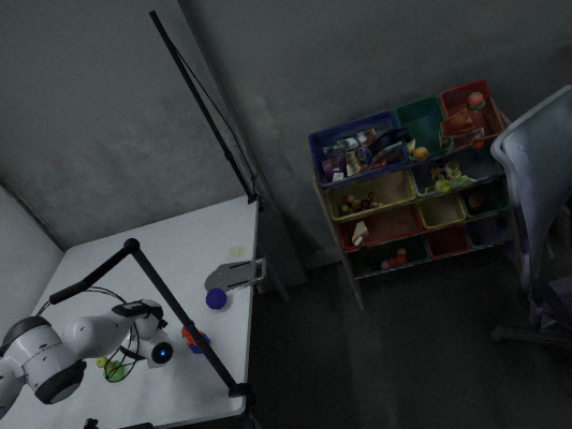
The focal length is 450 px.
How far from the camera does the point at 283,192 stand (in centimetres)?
254.8

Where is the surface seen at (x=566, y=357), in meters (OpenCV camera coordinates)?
(1.195, 0.612, 1.961)

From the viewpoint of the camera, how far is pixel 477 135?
6.295ft

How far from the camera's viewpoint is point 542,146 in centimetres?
161.8

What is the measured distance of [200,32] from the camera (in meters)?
2.02

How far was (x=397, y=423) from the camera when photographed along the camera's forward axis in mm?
1988

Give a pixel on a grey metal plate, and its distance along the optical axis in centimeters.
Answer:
[232, 275], 192.8 centimeters

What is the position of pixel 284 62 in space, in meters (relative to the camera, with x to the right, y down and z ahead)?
(-0.006, -0.704, 2.107)

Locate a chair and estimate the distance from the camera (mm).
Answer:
[539, 145], 1608 mm

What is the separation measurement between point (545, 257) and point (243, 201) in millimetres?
1598

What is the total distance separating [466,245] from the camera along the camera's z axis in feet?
7.61

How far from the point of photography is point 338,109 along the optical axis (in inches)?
88.76

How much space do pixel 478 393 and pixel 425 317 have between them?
457mm

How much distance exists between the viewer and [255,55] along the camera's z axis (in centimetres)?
208.3

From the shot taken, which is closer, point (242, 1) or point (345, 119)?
point (242, 1)

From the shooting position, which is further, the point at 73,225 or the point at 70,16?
the point at 73,225

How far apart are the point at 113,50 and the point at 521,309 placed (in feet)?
7.29

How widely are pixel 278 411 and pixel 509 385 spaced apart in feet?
3.45

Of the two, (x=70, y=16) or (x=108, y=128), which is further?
(x=108, y=128)
